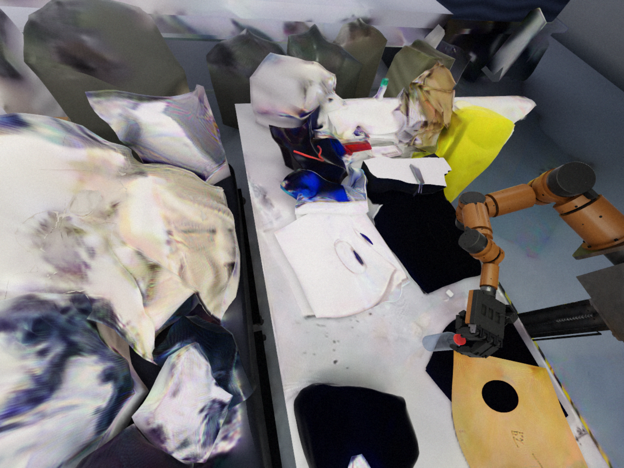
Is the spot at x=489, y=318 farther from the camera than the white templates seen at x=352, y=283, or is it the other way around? Comparing the spot at x=489, y=318 with the white templates seen at x=352, y=283, the object at greater depth is the white templates seen at x=352, y=283.
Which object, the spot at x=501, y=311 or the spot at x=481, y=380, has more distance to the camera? In this photo, of the spot at x=501, y=311 and the spot at x=481, y=380, the more distant one is the spot at x=481, y=380.
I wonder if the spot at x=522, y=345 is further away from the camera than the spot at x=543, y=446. Yes.
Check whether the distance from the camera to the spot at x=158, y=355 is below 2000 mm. Yes.
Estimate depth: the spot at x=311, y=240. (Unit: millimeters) Along the camera's viewing axis, the spot at x=311, y=240 is 1241 mm out.
